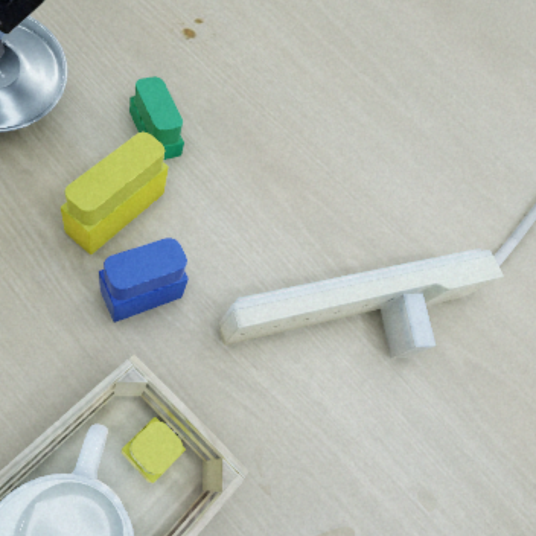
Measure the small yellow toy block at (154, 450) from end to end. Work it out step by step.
Real span ≈ 2.9 cm
Edges: (137, 433), (169, 465)
Span in pixels = √((169 − 137)² + (465 − 433)²) = 45 px
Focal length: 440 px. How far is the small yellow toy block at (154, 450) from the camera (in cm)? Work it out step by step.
Depth = focal length × real span ÷ span in pixels = 440 × 2.9 ÷ 45 = 28.4 cm
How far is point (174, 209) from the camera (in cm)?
40.6
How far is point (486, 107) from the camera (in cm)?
54.8
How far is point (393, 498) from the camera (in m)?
0.36
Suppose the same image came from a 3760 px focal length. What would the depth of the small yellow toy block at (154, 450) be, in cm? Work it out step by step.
Depth = focal length × real span ÷ span in pixels = 3760 × 2.9 ÷ 45 = 242.3 cm
